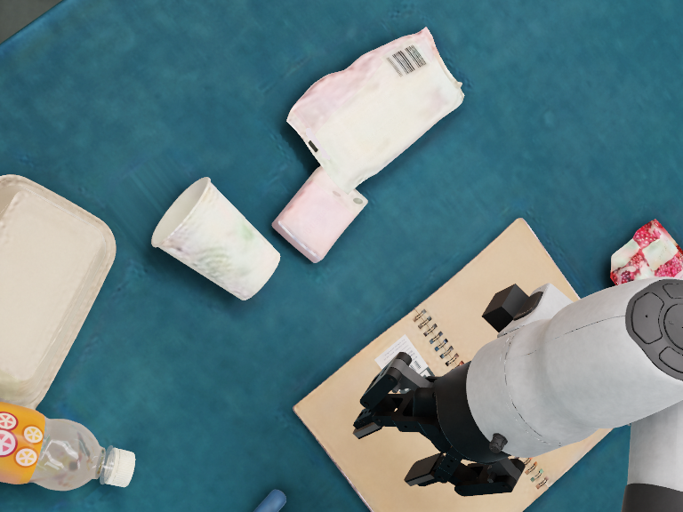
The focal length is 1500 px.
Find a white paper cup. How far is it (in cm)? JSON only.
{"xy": [197, 220], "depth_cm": 124.2}
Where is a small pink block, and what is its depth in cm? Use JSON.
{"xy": [325, 209], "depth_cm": 133.6}
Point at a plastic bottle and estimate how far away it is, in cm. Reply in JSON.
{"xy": [38, 453], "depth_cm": 117.3}
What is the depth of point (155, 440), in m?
1.269
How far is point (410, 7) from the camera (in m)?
1.428
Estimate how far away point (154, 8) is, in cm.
133.1
